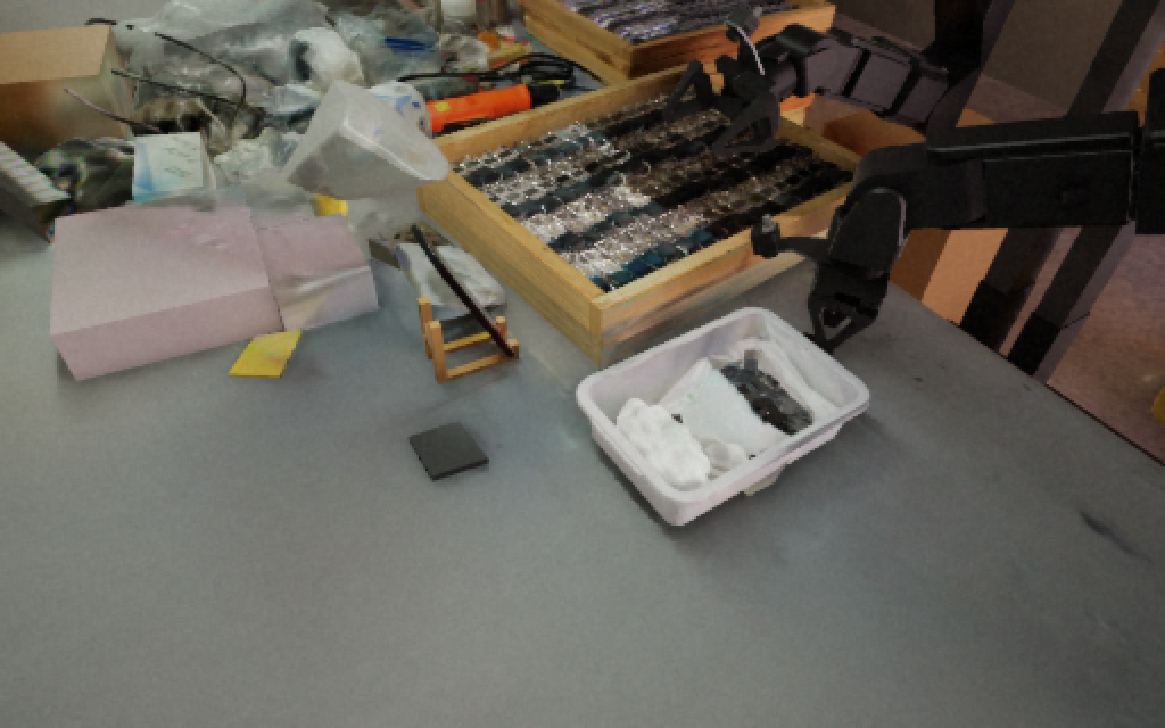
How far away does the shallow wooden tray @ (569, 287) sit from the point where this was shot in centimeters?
Approx. 77.2 centimetres
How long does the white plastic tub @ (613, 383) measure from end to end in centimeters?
Approx. 23.3 centimetres
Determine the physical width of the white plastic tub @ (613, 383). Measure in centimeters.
Approx. 15.8 centimetres
